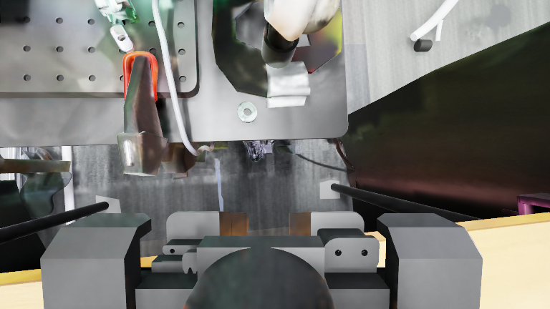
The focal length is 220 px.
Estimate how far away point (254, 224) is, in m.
1.044
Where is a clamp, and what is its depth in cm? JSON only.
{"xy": [140, 156], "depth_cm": 16.1}
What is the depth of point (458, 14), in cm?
121.4
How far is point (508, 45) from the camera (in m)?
0.365
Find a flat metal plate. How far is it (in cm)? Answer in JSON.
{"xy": [127, 42], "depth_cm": 19.1}
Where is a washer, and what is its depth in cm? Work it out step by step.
Position in the image: (240, 108)
Opposite edges: (247, 101), (247, 122)
Apparent size = 122 - 101 = 21 px
Physical size: about 2.1 cm
Distance = focal length * physical size / apparent size = 220 * 2.1 / 21 = 22.0 cm
